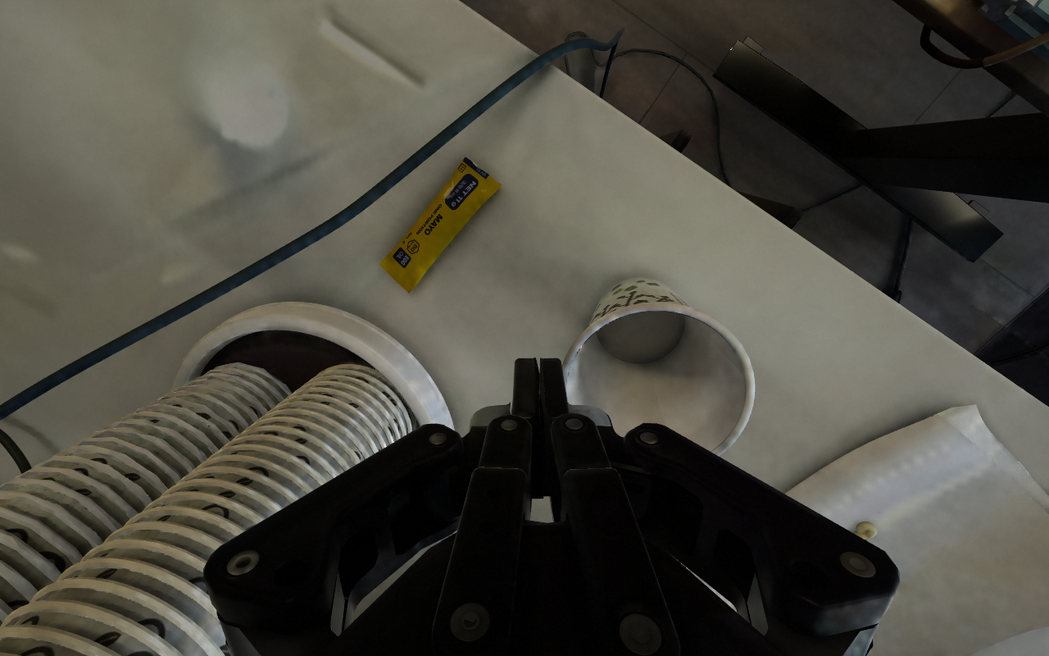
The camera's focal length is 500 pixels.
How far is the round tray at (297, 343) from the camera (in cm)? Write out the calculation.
Real size ≈ 16.7 cm
Opposite edges: (199, 341), (429, 374)
Apparent size = √((429 - 199)² + (374 - 341)²) = 232 px
Distance = focal length · real size / apparent size = 500 · 16.7 / 232 = 36.0 cm
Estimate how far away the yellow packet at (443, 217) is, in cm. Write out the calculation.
Real size ≈ 9.8 cm
Opposite edges: (392, 277), (483, 171)
Apparent size = √((483 - 392)² + (277 - 171)²) = 140 px
Distance = focal length · real size / apparent size = 500 · 9.8 / 140 = 35.0 cm
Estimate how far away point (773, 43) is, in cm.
99.7
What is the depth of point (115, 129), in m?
0.352
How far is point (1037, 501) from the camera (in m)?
0.333
